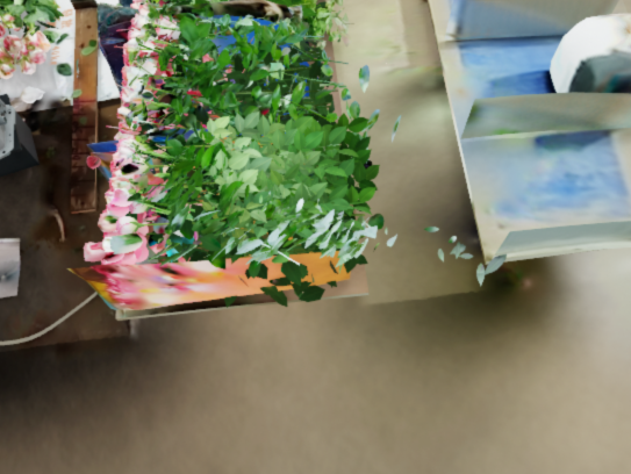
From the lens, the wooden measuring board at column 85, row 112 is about 6.9 feet away.
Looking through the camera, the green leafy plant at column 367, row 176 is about 5.0 feet away.
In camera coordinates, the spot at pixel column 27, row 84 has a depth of 7.1 feet.
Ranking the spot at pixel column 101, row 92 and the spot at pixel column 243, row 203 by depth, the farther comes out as the spot at pixel column 101, row 92.
